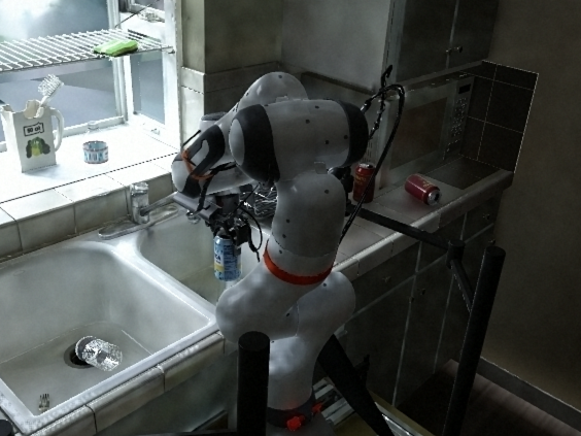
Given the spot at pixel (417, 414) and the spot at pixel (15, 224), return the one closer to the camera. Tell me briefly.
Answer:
the spot at pixel (15, 224)
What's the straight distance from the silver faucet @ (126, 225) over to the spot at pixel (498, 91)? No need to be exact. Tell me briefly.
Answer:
135 cm
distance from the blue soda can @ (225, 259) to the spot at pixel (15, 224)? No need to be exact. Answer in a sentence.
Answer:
The distance is about 53 cm.
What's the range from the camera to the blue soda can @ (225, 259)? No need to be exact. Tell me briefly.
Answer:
Estimated at 150 cm.
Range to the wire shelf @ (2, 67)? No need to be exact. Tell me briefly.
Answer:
About 158 cm from the camera.
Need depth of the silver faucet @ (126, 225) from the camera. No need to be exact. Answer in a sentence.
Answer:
It's roughly 170 cm from the lens.
